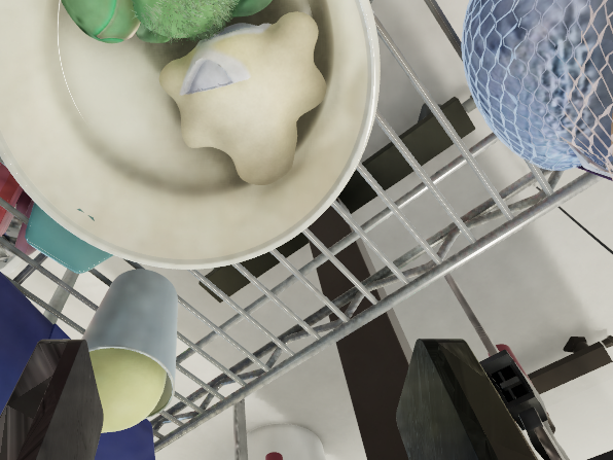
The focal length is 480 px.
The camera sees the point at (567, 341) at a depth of 4 feet.
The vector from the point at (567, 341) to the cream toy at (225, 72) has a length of 5 feet.
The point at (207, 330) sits 4 feet from the camera.
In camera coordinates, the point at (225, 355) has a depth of 4 feet.
